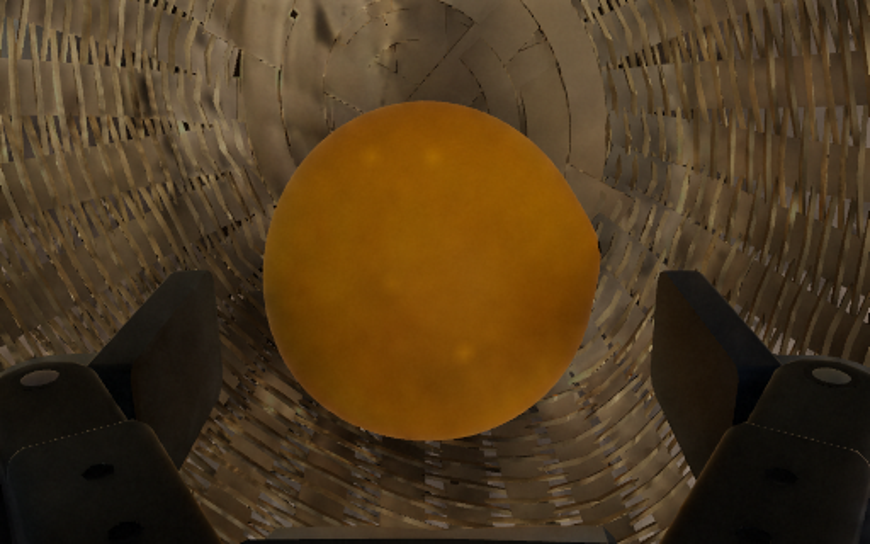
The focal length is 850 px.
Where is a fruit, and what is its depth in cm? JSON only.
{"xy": [379, 249], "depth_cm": 12.0}
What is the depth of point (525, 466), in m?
0.17
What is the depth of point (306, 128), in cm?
16.3
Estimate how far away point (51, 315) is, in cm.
14.4
